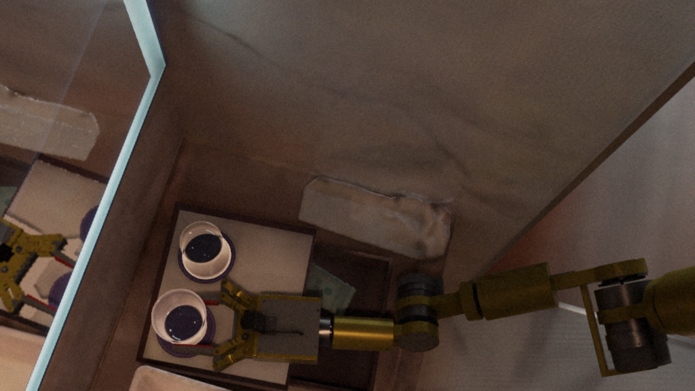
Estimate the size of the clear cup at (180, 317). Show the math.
Real span ≈ 7.5 cm
Endpoints: (151, 317), (206, 317)
Span in pixels = 206 − 151 = 55 px
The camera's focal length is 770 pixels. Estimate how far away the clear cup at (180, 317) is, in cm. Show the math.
Depth = focal length × real span / span in pixels = 770 × 7.5 / 55 = 105.0 cm
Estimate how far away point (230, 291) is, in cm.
116.3
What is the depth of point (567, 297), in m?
2.079
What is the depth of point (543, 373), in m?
2.009
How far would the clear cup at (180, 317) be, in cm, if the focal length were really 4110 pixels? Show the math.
Depth = focal length × real span / span in pixels = 4110 × 7.5 / 55 = 560.5 cm
